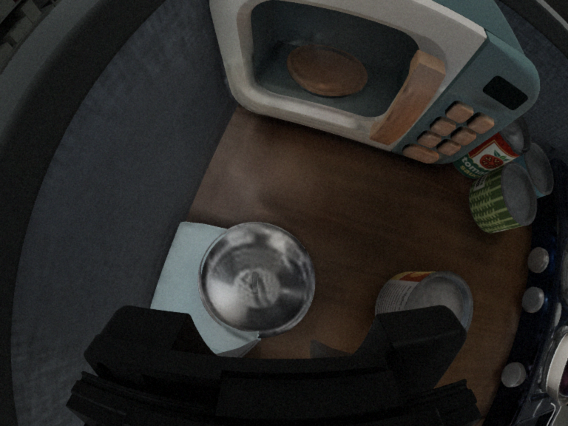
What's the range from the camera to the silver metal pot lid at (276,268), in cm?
Approximately 19.1cm.
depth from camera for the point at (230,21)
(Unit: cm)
It's roughly 12.2cm from the lens.
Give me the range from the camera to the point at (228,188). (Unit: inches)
About 8.5in from the camera.
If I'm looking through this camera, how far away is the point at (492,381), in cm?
The point at (492,381) sits about 17.3cm away.
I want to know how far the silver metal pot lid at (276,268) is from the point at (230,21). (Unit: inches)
Best guess: 7.0in.
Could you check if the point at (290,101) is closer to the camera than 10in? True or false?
true
